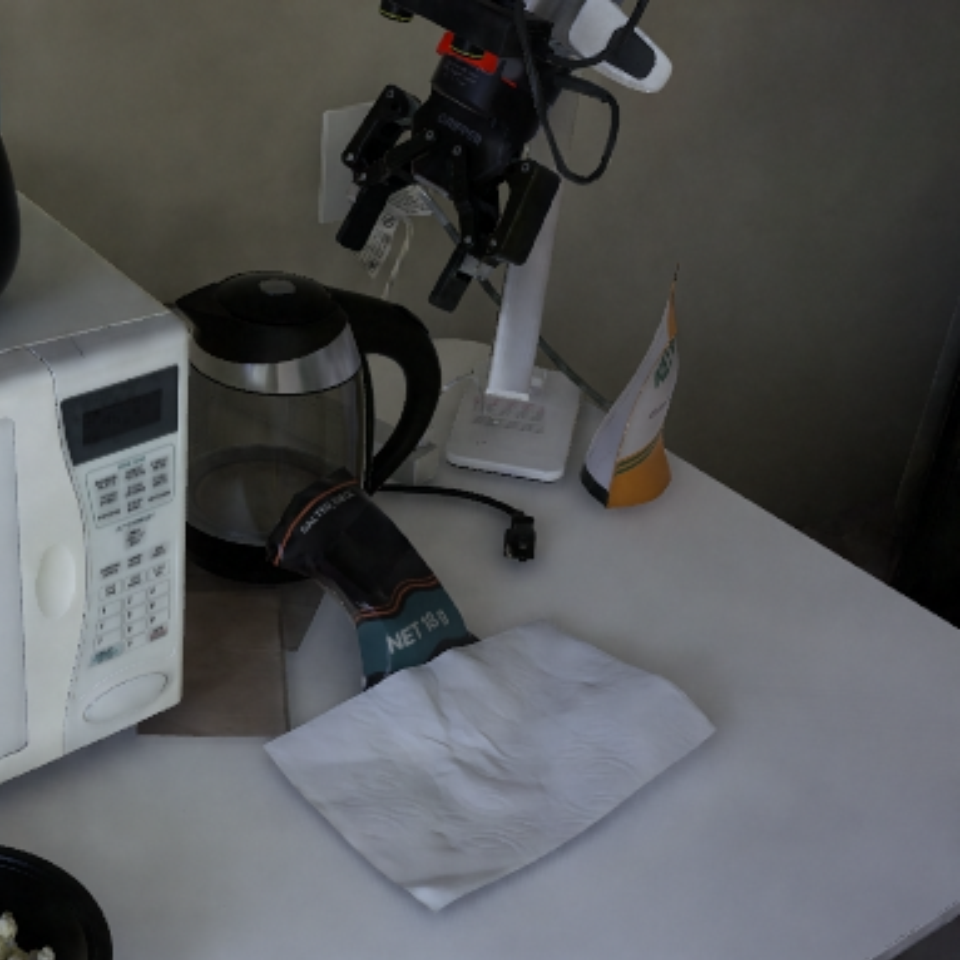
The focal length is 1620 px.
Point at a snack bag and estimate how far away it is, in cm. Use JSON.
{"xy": [369, 570], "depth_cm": 118.0}
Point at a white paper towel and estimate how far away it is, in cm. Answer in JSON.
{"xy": [480, 760], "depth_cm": 111.8}
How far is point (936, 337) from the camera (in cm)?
231.4
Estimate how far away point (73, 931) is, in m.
0.920
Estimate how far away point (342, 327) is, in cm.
122.4
